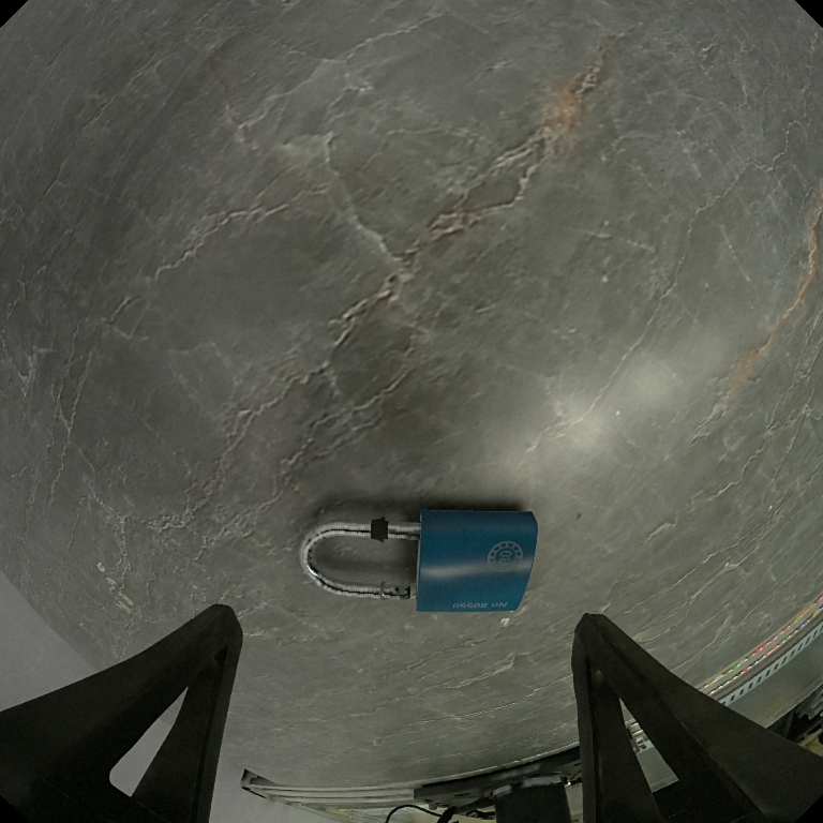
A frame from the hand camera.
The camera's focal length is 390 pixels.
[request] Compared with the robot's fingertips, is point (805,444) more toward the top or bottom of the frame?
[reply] Top.
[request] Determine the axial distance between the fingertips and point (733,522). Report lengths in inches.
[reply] 1.6
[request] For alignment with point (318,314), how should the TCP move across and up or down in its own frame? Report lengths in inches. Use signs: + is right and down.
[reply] (-0.9, -3.0)
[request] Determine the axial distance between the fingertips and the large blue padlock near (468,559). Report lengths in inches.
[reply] 0.9
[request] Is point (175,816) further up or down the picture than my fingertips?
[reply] Down.
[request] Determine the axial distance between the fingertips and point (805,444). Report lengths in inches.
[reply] 1.5
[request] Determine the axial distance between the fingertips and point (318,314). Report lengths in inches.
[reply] 1.5
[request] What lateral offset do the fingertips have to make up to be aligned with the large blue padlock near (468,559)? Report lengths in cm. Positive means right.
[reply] 1.8
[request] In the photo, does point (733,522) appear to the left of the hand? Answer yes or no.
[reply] No.
